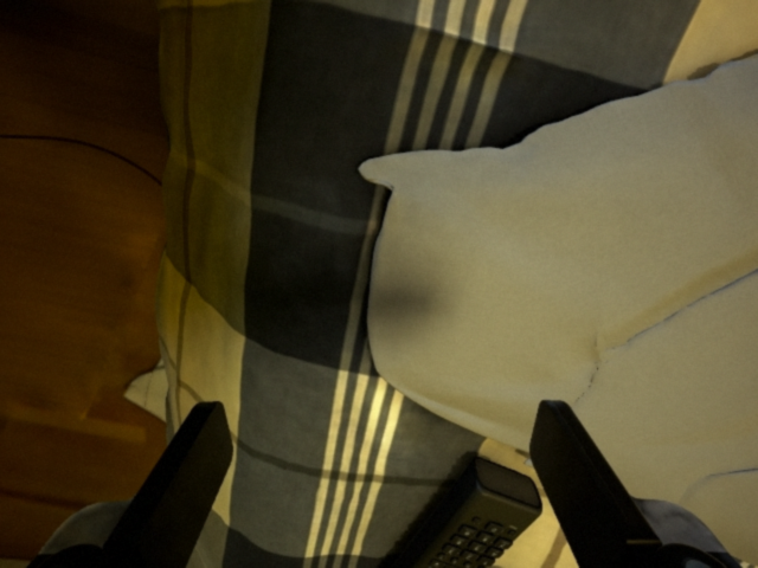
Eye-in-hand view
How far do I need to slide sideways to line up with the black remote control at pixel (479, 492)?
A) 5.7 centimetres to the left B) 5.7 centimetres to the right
B)
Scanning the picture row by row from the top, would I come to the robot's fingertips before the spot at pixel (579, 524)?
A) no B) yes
B)
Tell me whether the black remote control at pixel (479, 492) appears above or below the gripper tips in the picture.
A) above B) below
B)
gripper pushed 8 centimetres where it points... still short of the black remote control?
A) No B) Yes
A)
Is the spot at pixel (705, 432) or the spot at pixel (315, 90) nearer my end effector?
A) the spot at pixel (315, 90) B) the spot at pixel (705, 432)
A)
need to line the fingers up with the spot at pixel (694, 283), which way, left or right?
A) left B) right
B)
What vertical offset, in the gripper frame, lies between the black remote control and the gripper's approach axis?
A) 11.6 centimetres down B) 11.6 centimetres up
A)
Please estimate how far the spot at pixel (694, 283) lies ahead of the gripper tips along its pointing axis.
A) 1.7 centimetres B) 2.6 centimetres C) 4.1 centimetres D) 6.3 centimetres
D)
